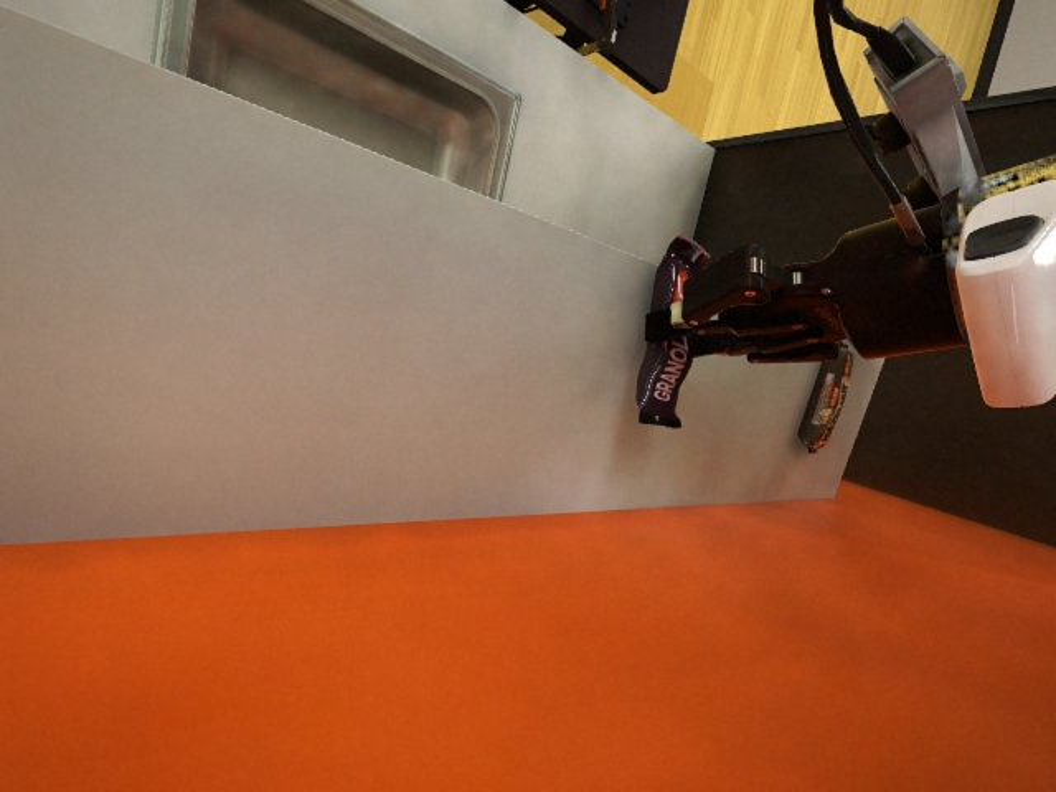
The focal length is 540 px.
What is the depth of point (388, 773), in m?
0.155
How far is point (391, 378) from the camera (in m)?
0.307
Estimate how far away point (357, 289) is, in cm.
28.1
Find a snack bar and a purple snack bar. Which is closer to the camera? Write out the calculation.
Snack bar: at (820, 405), depth ≈ 61.1 cm
Purple snack bar: at (677, 360), depth ≈ 38.5 cm
Compare the depths: 38.5 < 61.1
Closer: purple snack bar
